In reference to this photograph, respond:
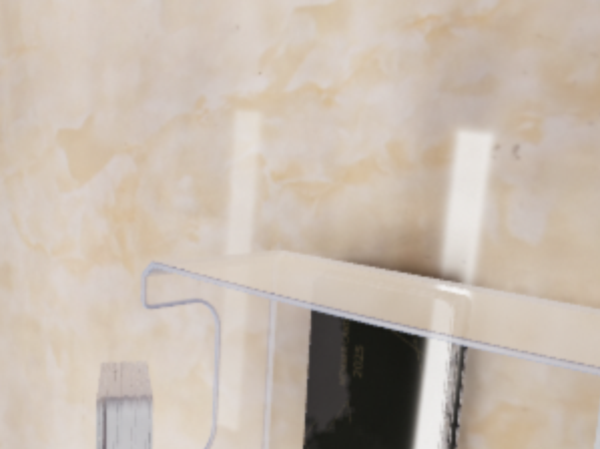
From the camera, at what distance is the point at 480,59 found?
0.871 feet

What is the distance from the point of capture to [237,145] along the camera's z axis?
1.087ft

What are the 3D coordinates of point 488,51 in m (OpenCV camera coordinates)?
(0.057, -0.052, 0.264)

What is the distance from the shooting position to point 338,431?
28.8 cm

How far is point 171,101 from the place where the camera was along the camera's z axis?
0.35 m

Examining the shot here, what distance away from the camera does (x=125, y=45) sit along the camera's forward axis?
36.9 centimetres

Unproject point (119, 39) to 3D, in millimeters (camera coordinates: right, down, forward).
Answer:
(-78, -79, 371)

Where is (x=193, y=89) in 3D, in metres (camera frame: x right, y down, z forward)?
(-0.043, -0.053, 0.344)

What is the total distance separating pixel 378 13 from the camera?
288 mm

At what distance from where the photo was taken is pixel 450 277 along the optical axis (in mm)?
275

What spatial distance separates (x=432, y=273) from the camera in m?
0.28

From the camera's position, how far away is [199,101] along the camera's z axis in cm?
34.3
